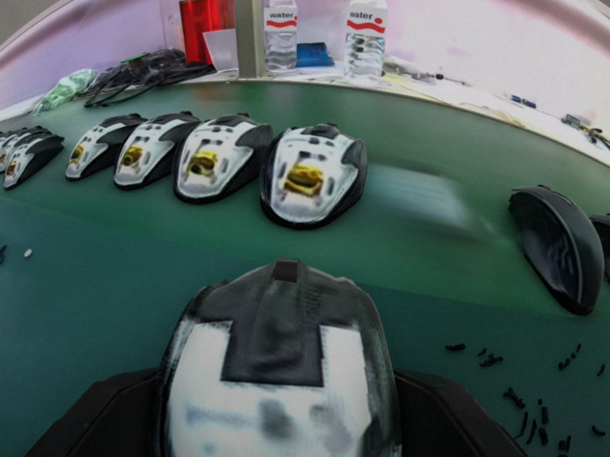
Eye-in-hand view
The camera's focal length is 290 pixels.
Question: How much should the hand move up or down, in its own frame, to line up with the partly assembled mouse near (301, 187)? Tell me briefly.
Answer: The gripper should go 6 cm up.

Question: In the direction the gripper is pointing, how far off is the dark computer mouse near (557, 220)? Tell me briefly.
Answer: 6 cm in the pointing direction.

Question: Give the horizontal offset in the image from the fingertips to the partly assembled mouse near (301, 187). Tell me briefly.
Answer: Maybe 1 cm right.

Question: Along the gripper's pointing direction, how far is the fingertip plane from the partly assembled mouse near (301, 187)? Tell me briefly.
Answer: It's 10 cm.

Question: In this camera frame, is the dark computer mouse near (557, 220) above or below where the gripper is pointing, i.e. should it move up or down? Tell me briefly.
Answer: Go up.

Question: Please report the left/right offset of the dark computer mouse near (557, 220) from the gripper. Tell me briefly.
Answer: Probably 18 cm right.

